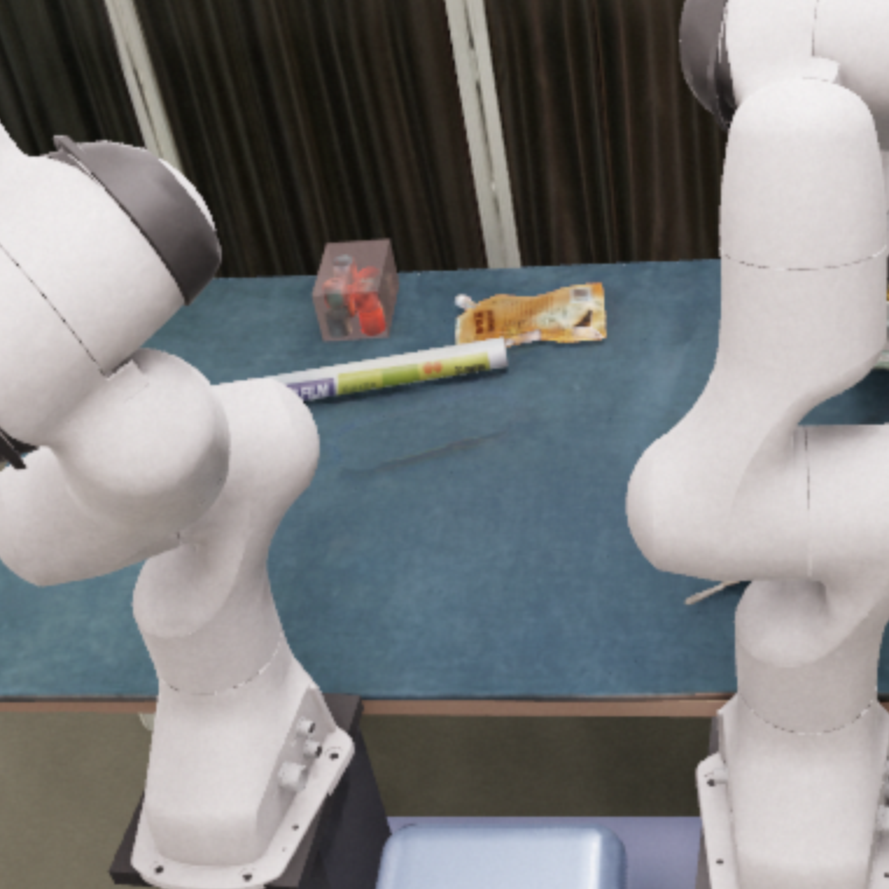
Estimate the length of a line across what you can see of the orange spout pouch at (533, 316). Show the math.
Physical span ~ 18.4 cm
Endpoints: (457, 324), (604, 310)
Span in the image = sqrt((604 - 457)**2 + (324 - 310)**2) = 148 px
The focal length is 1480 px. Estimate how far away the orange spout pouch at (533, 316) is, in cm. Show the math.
Distance = focal length * physical span / span in the image = 1480 * 18.4 / 148 = 184.0 cm
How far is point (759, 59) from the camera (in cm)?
98.1
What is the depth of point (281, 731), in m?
1.27
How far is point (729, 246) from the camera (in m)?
0.97
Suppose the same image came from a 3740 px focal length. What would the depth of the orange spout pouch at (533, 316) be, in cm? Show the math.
Distance = focal length * physical span / span in the image = 3740 * 18.4 / 148 = 465.0 cm
